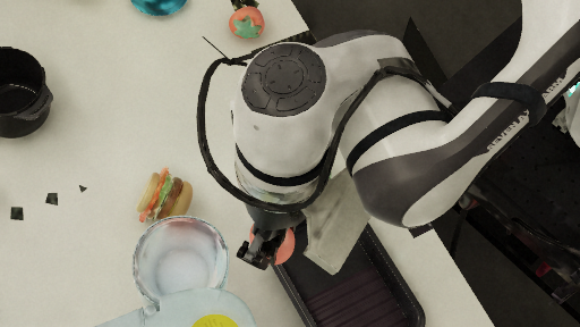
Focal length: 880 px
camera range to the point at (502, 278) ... 2.07 meters.
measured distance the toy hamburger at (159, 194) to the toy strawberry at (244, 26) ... 0.33 meters.
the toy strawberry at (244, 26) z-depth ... 1.38 meters.
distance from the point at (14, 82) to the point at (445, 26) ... 1.38 meters.
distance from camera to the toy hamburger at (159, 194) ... 1.20 meters.
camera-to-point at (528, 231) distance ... 1.27 meters.
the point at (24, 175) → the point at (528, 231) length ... 0.74 meters.
